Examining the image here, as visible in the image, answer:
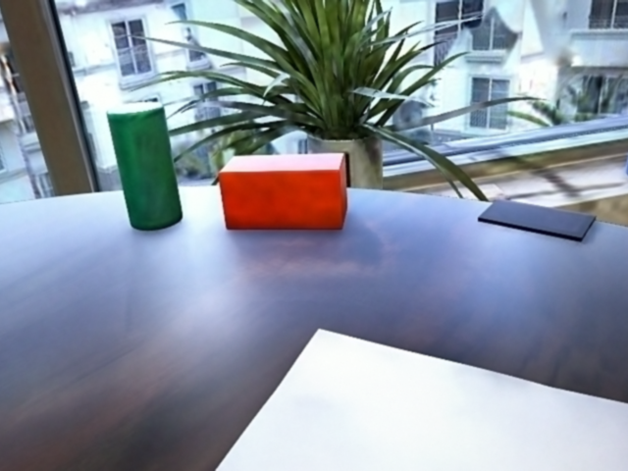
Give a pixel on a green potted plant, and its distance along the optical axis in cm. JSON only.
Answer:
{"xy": [329, 55], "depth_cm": 64.2}

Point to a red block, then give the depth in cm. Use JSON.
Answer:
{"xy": [277, 202], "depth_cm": 27.6}

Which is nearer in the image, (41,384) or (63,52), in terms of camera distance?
(41,384)

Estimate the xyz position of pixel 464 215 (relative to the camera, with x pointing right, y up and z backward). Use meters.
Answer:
(0.076, 0.010, -0.284)

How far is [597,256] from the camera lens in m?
0.237

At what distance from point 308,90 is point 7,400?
21.49 inches

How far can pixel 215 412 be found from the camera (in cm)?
16.7

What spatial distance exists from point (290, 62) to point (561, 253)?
19.46 inches

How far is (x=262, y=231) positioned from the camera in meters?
0.284

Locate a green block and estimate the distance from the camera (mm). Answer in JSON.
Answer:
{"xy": [139, 155], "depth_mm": 275}

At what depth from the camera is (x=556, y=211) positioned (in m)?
0.276

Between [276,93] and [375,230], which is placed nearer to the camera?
[375,230]

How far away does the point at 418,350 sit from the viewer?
0.187 meters

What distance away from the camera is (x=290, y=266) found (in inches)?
9.74

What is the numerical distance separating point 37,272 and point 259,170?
11.4 centimetres

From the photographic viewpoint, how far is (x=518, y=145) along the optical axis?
920 millimetres

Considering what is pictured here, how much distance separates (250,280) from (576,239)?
0.144m

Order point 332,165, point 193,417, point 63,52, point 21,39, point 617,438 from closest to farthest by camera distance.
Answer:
1. point 617,438
2. point 193,417
3. point 332,165
4. point 21,39
5. point 63,52

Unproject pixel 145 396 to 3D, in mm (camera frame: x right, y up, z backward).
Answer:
(-53, -51, -175)

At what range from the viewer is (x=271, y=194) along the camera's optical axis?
0.900 ft
